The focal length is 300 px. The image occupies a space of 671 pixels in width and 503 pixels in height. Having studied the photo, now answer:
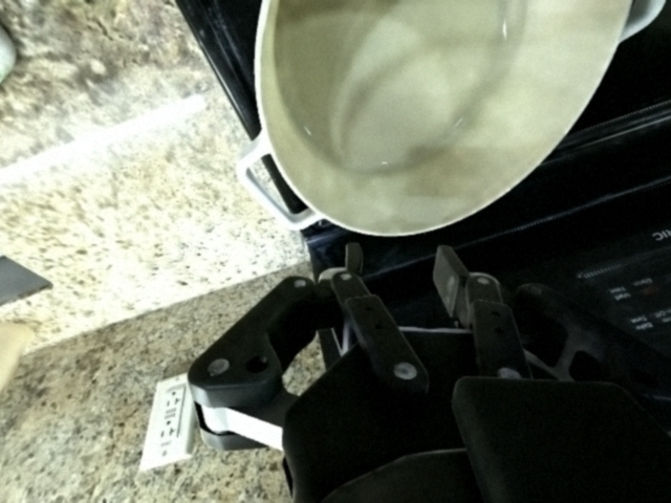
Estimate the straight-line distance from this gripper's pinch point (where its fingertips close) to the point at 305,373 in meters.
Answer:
0.307

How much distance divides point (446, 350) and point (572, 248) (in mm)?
295

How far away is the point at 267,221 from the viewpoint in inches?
18.53

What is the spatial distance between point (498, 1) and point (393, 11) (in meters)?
0.094

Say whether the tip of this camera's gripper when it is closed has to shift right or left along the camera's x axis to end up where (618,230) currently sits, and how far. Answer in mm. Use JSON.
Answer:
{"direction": "right", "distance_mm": 252}

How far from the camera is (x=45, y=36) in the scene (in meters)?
0.277

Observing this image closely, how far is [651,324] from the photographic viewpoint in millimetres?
260

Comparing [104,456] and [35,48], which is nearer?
[35,48]

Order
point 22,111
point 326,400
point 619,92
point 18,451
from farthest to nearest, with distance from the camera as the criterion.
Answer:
point 18,451 > point 619,92 > point 22,111 > point 326,400

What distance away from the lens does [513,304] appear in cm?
11.9

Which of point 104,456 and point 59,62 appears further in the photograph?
point 104,456

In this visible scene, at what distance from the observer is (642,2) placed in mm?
201

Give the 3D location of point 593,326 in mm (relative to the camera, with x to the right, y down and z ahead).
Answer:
(85, 25, 98)

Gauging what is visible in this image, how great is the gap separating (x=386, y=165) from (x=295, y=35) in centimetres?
15.4

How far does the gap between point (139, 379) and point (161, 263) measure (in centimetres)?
18.9

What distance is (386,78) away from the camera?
28.3 centimetres

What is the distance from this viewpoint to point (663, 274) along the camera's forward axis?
0.900 feet

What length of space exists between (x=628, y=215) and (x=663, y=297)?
0.307 feet

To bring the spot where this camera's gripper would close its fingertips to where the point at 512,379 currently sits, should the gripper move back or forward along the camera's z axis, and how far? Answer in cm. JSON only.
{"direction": "back", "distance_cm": 13.0}

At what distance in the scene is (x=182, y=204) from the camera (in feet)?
1.393

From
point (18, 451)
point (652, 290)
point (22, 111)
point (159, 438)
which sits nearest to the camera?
point (652, 290)

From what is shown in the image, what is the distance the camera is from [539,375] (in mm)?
82

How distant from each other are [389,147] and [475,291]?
0.254m

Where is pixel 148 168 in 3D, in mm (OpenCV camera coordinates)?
(-229, -102, 379)

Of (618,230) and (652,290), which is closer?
(652,290)

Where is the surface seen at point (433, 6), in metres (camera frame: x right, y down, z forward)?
(0.082, -0.204, 0.251)

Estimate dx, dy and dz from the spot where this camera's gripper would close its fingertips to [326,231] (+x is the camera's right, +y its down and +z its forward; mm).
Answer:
(-47, -33, 253)
